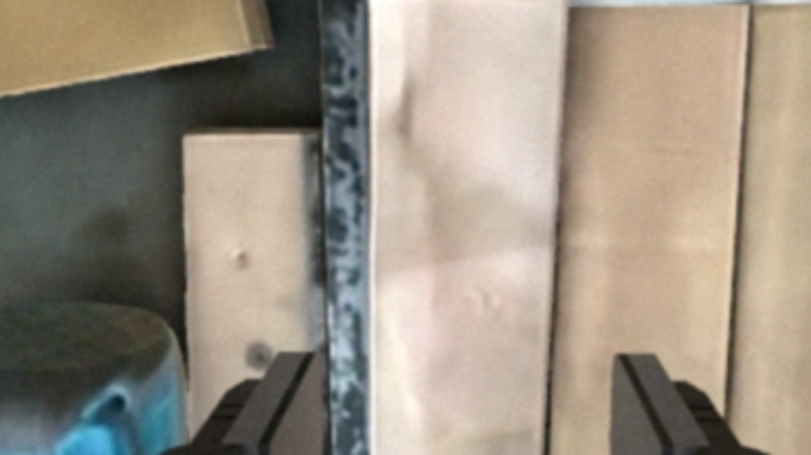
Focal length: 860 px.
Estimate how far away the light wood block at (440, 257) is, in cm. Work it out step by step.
True size ≈ 4.6 cm
Edge pixels: (369, 257), (553, 257)
Size in pixels = 553 - 369 = 184 px
Distance from the camera = focal length * true size / size in pixels = 860 * 4.6 / 184 = 21.5 cm
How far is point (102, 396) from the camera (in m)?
0.189
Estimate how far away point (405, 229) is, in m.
0.212
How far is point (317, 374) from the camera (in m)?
0.150
